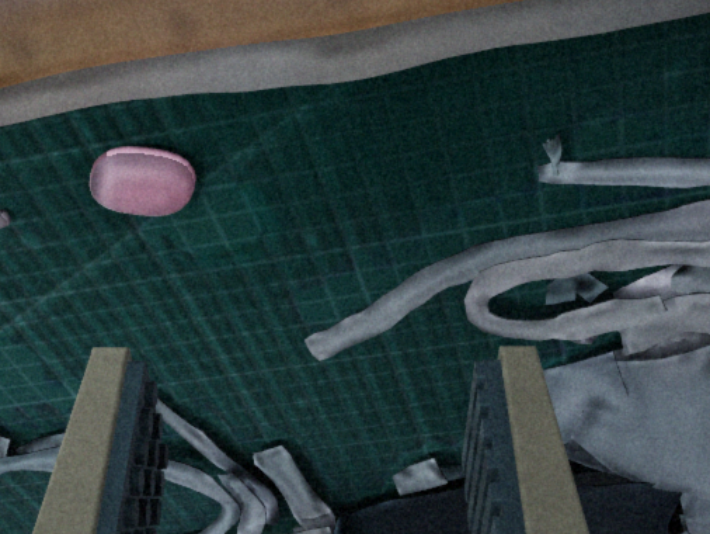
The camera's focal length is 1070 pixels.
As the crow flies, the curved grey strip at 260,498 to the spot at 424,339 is 106mm.
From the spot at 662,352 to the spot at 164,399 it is 151mm.
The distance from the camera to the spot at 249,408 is 341mm.
